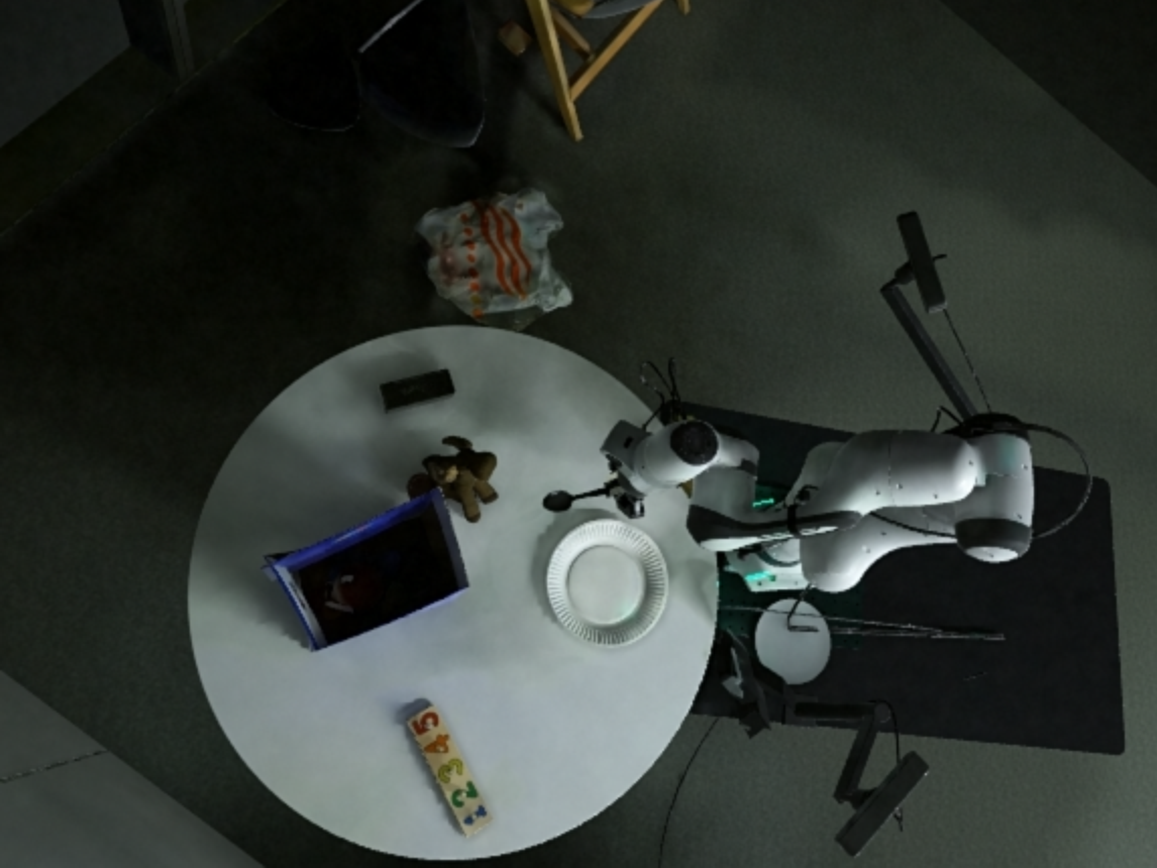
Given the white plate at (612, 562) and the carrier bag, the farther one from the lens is the carrier bag.
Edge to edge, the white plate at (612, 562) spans 23 centimetres.
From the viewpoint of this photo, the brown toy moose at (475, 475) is 165 centimetres away.
